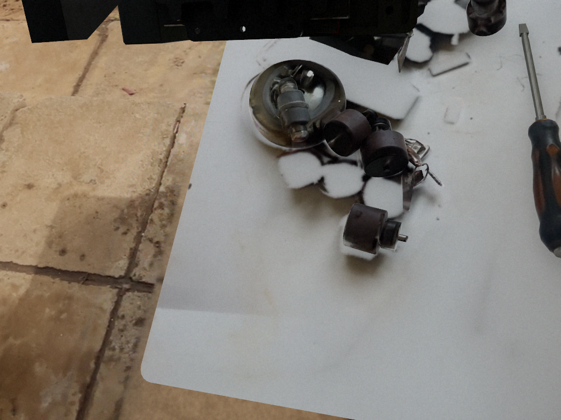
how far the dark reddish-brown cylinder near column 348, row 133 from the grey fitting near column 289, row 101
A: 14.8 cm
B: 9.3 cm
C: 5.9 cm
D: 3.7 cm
C
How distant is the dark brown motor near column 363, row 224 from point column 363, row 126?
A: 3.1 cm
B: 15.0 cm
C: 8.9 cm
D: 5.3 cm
C
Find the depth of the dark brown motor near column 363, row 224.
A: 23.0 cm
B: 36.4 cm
B
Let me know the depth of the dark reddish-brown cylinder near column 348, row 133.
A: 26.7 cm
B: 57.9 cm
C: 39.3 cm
C
